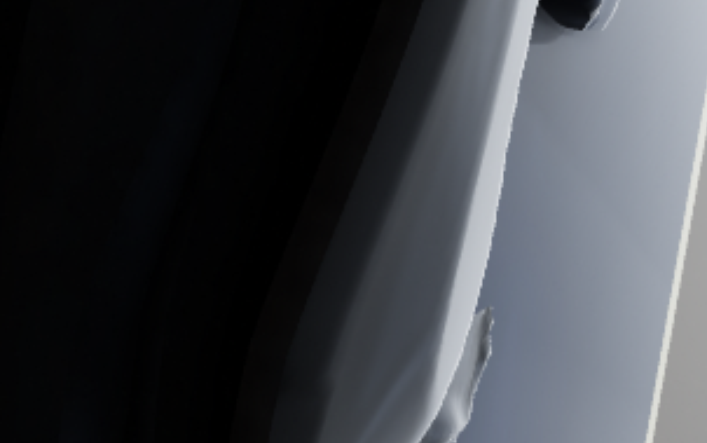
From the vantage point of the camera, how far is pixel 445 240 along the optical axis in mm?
203

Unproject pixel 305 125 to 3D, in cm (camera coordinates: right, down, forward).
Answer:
(-0.8, -1.6, 19.3)

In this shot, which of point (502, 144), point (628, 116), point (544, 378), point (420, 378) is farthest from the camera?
point (628, 116)

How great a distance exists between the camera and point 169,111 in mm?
172

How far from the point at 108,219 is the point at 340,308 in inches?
1.44

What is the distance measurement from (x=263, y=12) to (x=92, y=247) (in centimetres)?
4.4

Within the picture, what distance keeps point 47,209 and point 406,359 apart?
67 millimetres

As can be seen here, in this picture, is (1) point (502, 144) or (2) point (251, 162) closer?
(2) point (251, 162)

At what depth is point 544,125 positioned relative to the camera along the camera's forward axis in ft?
1.913

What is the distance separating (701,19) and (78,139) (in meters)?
0.859

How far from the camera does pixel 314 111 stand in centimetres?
19.4

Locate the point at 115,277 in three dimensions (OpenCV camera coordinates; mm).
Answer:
(-35, 8, 174)

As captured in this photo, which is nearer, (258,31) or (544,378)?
(258,31)

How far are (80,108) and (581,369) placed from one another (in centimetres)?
61.4

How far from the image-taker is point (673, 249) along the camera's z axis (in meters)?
1.000

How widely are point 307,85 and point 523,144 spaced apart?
0.377 metres

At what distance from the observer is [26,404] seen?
173mm

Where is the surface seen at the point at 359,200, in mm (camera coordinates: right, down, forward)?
(1, -3, 173)

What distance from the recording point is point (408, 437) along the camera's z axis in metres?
0.221

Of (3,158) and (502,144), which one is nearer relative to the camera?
(3,158)

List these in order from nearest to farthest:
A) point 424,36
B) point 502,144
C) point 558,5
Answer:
point 424,36, point 502,144, point 558,5

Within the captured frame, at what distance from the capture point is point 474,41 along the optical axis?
0.186m

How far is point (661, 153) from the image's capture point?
2.891ft
